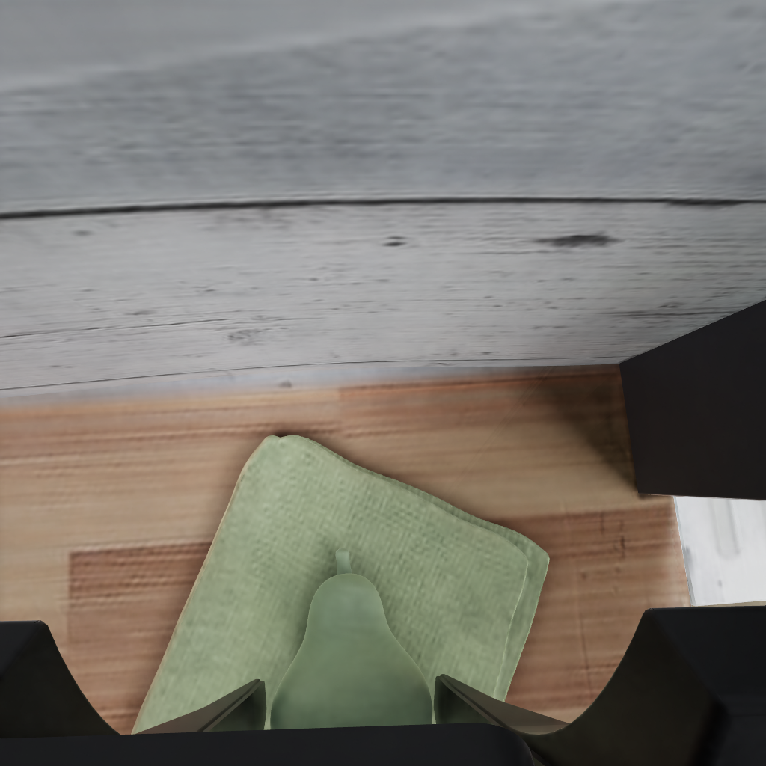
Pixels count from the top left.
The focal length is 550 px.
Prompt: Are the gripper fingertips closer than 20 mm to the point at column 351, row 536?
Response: no

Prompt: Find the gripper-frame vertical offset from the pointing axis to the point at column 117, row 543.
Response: up 17 mm

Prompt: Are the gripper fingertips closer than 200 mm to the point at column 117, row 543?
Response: yes

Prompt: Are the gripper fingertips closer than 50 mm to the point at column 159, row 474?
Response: no

